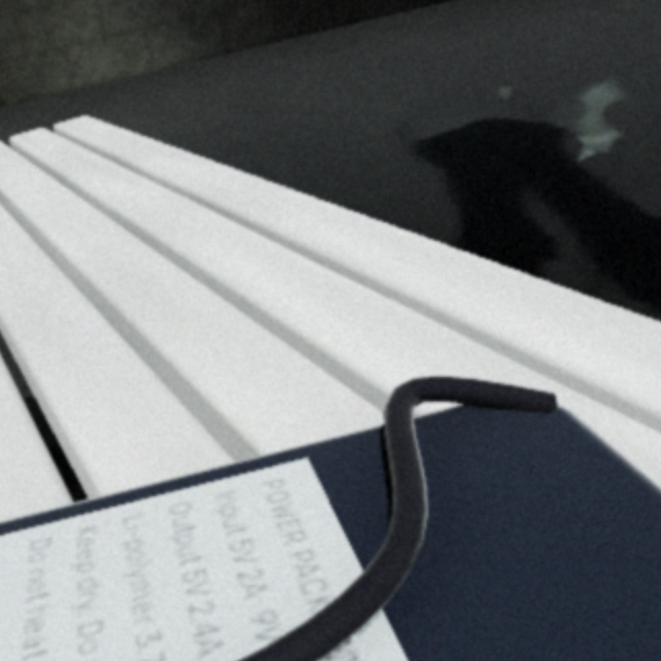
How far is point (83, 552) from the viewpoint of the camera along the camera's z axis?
0.321 ft

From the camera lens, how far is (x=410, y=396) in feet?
0.374

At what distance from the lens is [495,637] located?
80 mm

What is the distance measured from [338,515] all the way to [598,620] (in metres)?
0.032

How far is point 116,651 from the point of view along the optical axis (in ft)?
0.268

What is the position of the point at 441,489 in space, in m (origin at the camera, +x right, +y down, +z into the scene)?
(0.014, 0.021, 0.103)

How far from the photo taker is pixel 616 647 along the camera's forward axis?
78mm

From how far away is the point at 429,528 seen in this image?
97 millimetres

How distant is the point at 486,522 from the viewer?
97mm

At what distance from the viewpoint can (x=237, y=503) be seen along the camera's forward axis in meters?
0.104

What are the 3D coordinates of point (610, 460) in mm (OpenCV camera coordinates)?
(34, 17, 105)

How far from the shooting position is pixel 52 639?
0.276ft

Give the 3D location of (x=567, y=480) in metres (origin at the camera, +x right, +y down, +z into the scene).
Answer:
(0.028, 0.019, 0.102)
